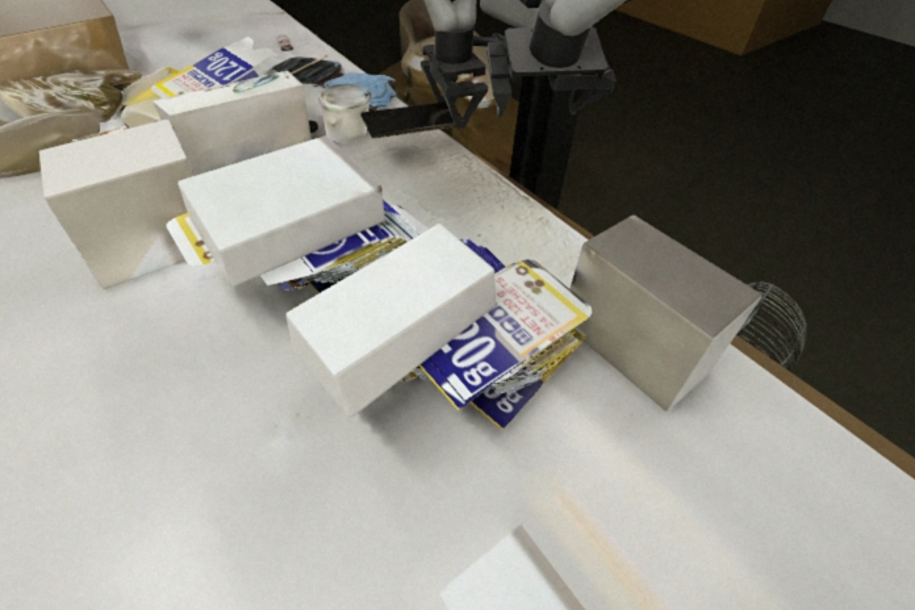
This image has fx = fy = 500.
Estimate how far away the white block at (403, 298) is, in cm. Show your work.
Real size ≈ 18.2 cm
Opposite edges: (311, 371), (469, 248)
Size in the image = √((469 - 311)² + (371 - 248)²) = 200 px
Depth = focal length × real size / size in the image = 500 × 18.2 / 200 = 45.5 cm
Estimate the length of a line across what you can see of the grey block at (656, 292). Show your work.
Real size ≈ 15.1 cm
Opposite edges: (609, 362), (687, 248)
Size in the image = √((687 - 609)² + (362 - 248)²) = 138 px
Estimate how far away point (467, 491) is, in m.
0.47
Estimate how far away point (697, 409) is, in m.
0.53
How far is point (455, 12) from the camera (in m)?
0.70
